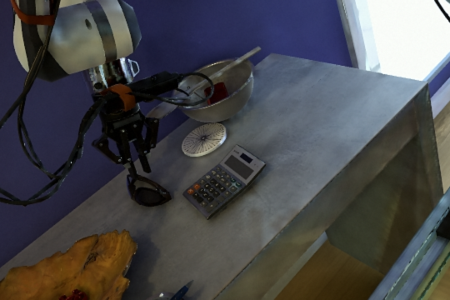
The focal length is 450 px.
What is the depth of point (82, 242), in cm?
78.7
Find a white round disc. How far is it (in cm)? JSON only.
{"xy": [207, 135], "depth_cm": 97.5}
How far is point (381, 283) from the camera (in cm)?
50.8
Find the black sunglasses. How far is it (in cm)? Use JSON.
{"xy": [140, 193], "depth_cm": 86.5}
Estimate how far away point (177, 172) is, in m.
0.926
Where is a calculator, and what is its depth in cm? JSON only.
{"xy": [202, 192], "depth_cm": 82.6}
